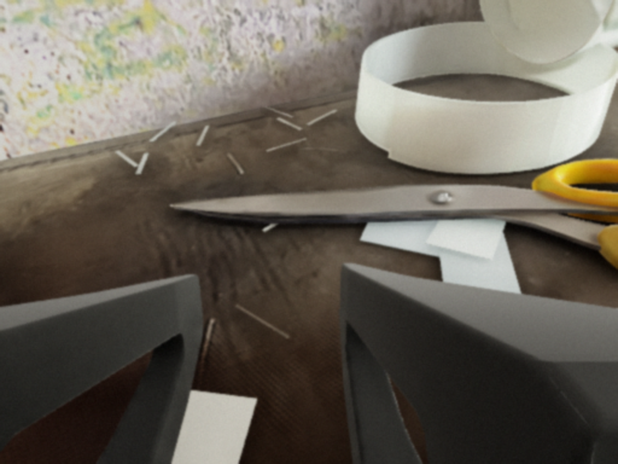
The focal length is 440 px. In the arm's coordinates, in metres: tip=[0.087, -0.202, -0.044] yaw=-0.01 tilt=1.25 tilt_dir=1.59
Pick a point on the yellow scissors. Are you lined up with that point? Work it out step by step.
Yellow scissors: at (290, 209)
Where the gripper would land if lowered vertically: (295, 421)
Offset right in the picture ≈ -0.005 m
Offset up in the picture ≈ 0.098 m
Picture right, in the arm's axes = (cos(yaw), sin(yaw)) = (cos(-0.01), sin(-0.01)) = (1.000, -0.010)
Picture up, in the arm's axes = (-sin(yaw), cos(yaw)) = (0.010, 1.000)
Move = offset right * picture right + offset up * picture up = -0.005 * (1.000, -0.010) + 0.098 * (0.010, 1.000) = (-0.004, 0.098) m
Goal = tip + move = (0.087, -0.202) + (-0.004, 0.098) = (0.083, -0.104) m
Length of the move = sqrt((-0.004)^2 + 0.098^2) = 0.098 m
Lined up (within 0.02 m)? 0.098 >= 0.02, so no
